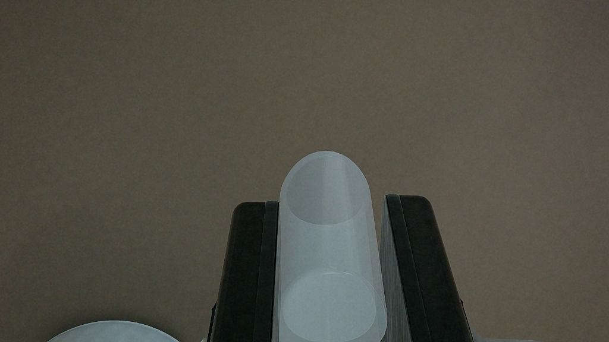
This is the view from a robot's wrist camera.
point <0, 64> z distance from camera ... 10.5 inches
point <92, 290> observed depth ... 10.2 inches
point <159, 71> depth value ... 10.6 inches
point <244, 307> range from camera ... 2.8 inches
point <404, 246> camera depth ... 3.1 inches
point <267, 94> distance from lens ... 10.6 inches
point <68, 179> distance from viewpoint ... 10.3 inches
